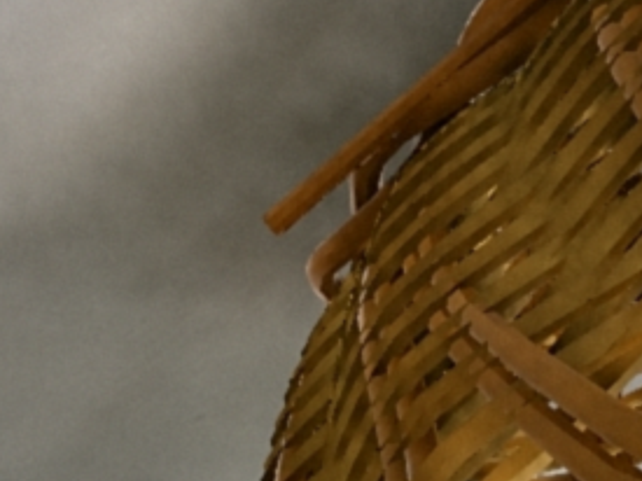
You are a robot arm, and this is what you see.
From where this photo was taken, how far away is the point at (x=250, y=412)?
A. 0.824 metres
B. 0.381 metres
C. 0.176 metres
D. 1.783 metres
C.
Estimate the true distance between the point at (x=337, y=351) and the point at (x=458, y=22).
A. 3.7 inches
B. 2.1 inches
B.
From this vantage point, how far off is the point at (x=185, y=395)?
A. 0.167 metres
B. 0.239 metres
A.
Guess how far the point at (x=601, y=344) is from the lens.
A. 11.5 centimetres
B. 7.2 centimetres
B.
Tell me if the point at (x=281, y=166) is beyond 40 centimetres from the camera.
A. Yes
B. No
B.
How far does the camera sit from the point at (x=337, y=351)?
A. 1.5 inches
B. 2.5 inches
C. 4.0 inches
C.
